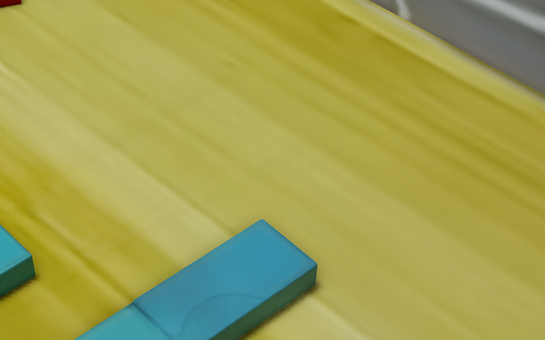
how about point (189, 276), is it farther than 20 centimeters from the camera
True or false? true
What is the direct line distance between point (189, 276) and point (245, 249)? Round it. 2 centimeters
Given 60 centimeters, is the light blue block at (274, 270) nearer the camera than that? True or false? true
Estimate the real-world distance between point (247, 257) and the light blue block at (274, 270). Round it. 1 centimeter
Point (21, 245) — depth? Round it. 36 centimeters
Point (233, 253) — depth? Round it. 36 centimeters
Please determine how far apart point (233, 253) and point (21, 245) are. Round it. 7 centimeters
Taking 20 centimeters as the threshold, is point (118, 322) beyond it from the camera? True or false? true
